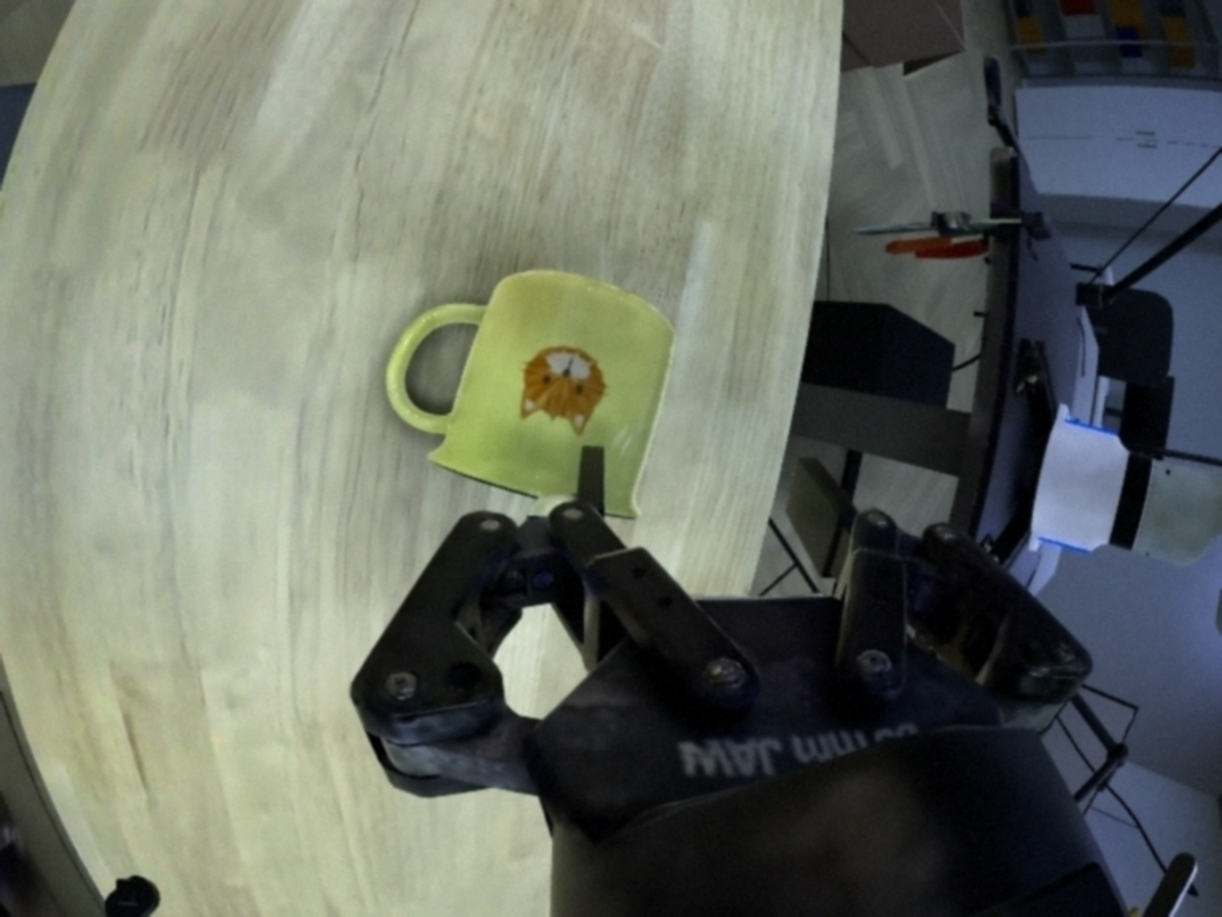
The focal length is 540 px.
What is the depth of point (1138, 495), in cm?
39.0
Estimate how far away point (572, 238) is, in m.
0.271
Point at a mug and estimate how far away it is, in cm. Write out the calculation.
Location: (519, 401)
Edges: (502, 488), (554, 270)
Span in pixels = sqrt((554 - 502)^2 + (488 - 270)^2) = 224 px
Actual span ≈ 8.4 cm
Depth = focal length * actual span / span in pixels = 540 * 8.4 / 224 = 20.2 cm
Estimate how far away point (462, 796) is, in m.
0.309
